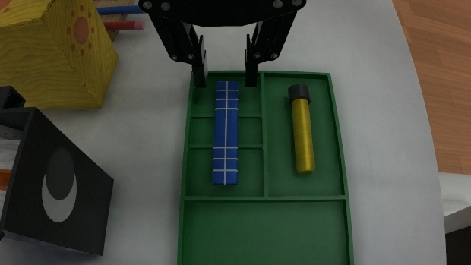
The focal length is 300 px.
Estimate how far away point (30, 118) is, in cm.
10.7
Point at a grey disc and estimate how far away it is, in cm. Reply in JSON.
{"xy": [11, 133], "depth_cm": 11.9}
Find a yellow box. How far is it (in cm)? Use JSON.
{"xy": [52, 48], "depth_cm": 15.3}
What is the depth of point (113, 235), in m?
0.187
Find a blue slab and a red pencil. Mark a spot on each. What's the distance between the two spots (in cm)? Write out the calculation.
Blue slab: pixel (227, 89), depth ≈ 21.5 cm
Red pencil: pixel (126, 25), depth ≈ 23.6 cm
Gap across the image ≈ 11.4 cm
Depth gap = 23.6 - 21.5 = 2.1 cm
Straight-line distance = sqrt(gap across the image^2 + depth gap^2) = sqrt(11.4^2 + 2.1^2) = 11.6 cm
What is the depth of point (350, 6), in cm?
26.8
